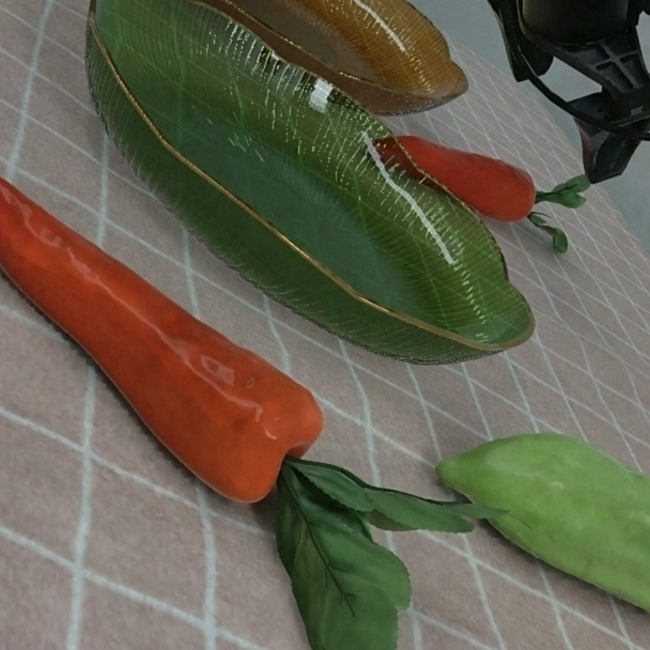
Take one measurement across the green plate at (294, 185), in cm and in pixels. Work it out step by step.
True size ≈ 23.9 cm
Edges: (85, 29), (510, 348)
Size in the image = √((510 − 85)² + (348 − 29)²) = 531 px
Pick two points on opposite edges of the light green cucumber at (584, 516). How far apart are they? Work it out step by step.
True size ≈ 4.7 cm
Edges: (556, 567), (616, 460)
Size in the image = √((616 − 556)² + (567 − 460)²) = 123 px
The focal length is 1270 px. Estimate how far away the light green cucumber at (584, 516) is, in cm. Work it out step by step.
Distance from the camera = focal length × true size ÷ size in the image = 1270 × 4.7 ÷ 123 = 48.5 cm
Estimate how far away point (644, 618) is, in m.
0.500
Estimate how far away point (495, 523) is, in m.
0.465
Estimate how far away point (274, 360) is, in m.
0.468
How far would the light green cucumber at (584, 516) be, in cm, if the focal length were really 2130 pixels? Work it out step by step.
Distance from the camera = focal length × true size ÷ size in the image = 2130 × 4.7 ÷ 123 = 81.4 cm
